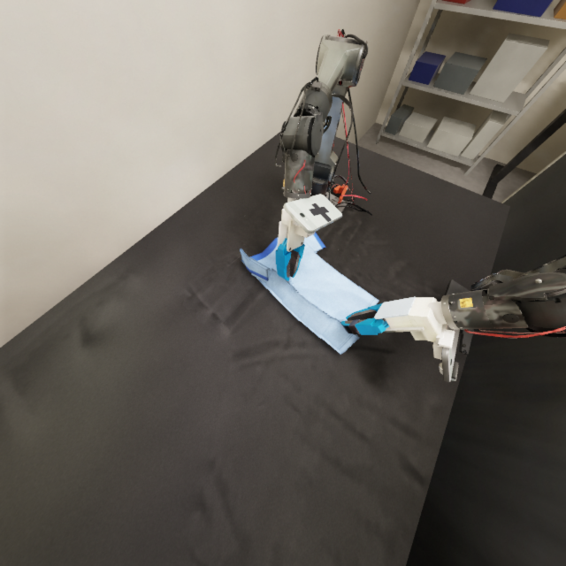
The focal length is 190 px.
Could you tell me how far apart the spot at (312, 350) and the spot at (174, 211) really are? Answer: About 74.5 cm, straight-line.
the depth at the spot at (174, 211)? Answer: About 76.9 cm.
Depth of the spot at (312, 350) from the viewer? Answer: Around 54.2 cm.
